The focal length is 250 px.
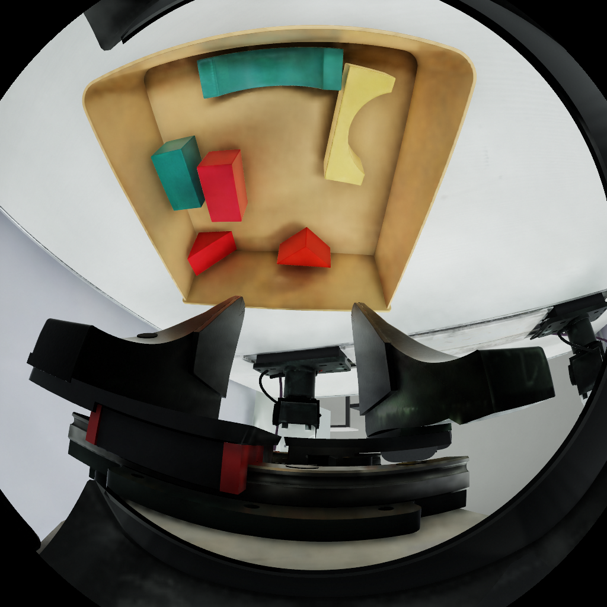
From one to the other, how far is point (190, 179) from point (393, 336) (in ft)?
0.52

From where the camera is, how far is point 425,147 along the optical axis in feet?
0.36

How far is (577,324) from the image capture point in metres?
0.27

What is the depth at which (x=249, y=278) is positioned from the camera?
0.743 ft

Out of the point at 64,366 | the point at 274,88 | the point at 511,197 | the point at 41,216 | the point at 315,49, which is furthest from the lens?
the point at 41,216

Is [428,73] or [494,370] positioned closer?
[494,370]

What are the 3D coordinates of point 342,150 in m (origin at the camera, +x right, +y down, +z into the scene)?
(0.023, -0.090, 0.129)

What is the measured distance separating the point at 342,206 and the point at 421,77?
4.75 inches

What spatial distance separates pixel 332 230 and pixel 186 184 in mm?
129

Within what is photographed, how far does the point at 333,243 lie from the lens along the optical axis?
232 mm

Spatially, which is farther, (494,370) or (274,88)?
(274,88)

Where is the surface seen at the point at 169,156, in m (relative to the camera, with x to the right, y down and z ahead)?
(-0.088, -0.096, 0.129)

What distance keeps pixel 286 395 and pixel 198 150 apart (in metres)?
0.43

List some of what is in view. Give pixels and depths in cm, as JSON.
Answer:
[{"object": "red rectangular block", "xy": [221, 173], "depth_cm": 14.3}, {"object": "teal block", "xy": [291, 61], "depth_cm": 9.2}, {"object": "yellow arch block", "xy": [360, 83], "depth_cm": 9.2}, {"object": "red triangular block", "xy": [310, 248], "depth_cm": 20.7}]

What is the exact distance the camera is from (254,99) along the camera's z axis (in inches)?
4.74

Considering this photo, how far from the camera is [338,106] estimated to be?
11.0 centimetres

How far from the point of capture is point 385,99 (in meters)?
0.12

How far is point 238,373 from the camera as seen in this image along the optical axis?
639mm
